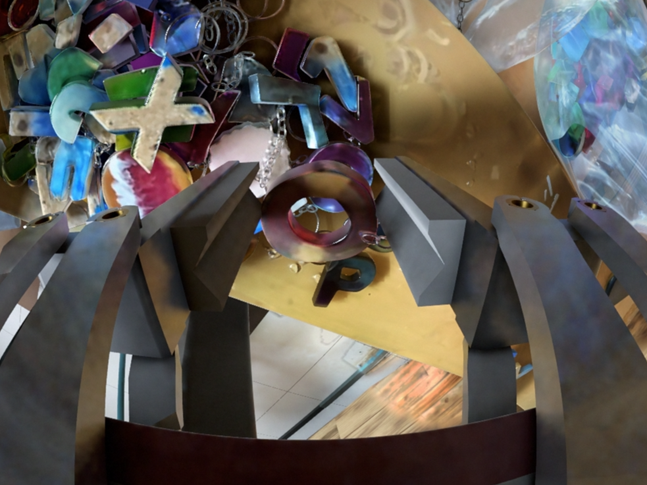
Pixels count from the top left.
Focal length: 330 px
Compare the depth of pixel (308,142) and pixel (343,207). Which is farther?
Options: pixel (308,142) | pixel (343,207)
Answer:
pixel (308,142)
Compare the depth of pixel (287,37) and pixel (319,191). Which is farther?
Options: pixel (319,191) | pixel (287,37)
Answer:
pixel (287,37)
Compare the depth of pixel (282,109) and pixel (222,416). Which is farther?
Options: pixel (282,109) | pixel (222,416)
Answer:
pixel (222,416)
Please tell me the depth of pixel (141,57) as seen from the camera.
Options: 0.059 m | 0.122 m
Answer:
0.122 m
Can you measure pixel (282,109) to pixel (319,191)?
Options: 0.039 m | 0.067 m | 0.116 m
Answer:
0.067 m
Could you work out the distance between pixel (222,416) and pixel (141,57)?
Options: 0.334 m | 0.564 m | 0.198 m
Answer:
0.564 m
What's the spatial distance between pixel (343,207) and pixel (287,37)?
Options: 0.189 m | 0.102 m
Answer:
0.102 m
